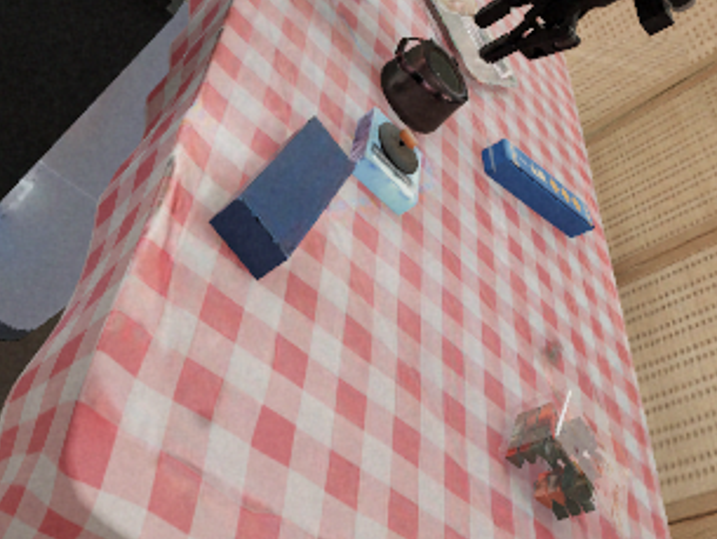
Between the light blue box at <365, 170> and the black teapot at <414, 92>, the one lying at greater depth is the black teapot.
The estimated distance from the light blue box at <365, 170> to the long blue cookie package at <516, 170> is 13 in.
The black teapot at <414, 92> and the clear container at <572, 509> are 18 in apart.
